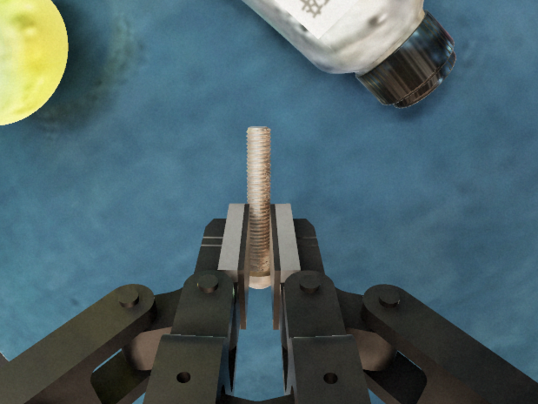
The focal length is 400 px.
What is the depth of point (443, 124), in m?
0.177
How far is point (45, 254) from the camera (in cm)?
22.8
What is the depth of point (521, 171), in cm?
18.2
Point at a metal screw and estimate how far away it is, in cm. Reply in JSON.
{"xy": [255, 178], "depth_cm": 12.4}
